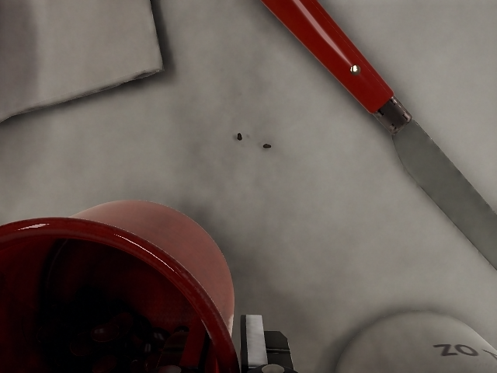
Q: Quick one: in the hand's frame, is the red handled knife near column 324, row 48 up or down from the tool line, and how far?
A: up by 0.102 m
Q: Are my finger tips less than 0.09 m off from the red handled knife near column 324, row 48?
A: no
